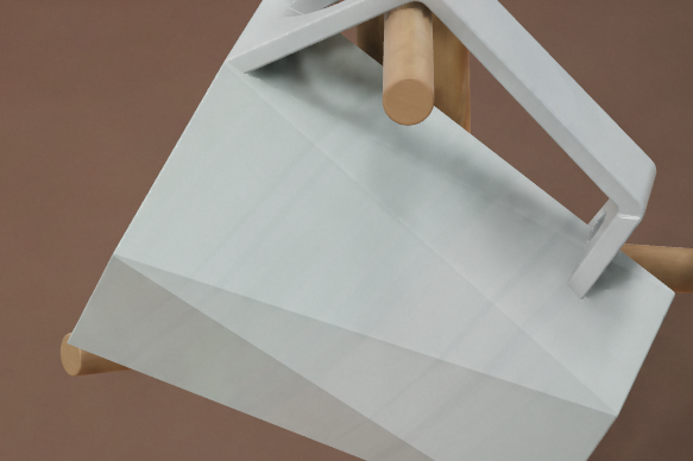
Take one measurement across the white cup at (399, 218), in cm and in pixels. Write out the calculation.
Actual size ~ 10.7 cm
Opposite edges: (182, 133), (663, 321)
Size in pixels = sqrt((663 - 182)**2 + (321 - 133)**2) = 516 px
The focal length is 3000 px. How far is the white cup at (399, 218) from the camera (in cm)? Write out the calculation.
Depth = focal length * actual size / size in pixels = 3000 * 10.7 / 516 = 62.2 cm
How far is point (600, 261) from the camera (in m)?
0.610
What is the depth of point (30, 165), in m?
0.957
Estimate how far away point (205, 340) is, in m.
0.618
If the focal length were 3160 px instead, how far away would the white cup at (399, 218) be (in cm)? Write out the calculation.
Depth = focal length * actual size / size in pixels = 3160 * 10.7 / 516 = 65.5 cm
